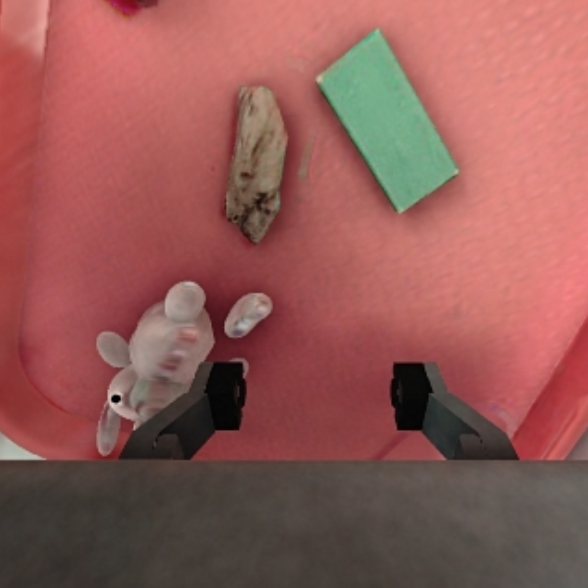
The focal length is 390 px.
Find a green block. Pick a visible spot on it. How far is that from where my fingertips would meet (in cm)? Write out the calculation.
Where the fingertips would meet: pixel (318, 374), depth ≈ 14.5 cm
Green block: pixel (397, 162), depth ≈ 15.8 cm
Ahead = object depth - fingertip depth = 15.8 - 14.5 = 1.3 cm
Right of the fingertips ≈ 3.2 cm
Down from the fingertips ≈ -8.2 cm
Straight-line distance = √(ahead² + right² + down²) = √(1.3² + 3.2² + (-8.2)²) = 8.9 cm
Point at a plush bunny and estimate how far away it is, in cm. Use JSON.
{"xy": [190, 334], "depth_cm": 17.0}
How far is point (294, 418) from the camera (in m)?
0.21
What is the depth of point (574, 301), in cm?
18.5
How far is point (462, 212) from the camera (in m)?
0.17
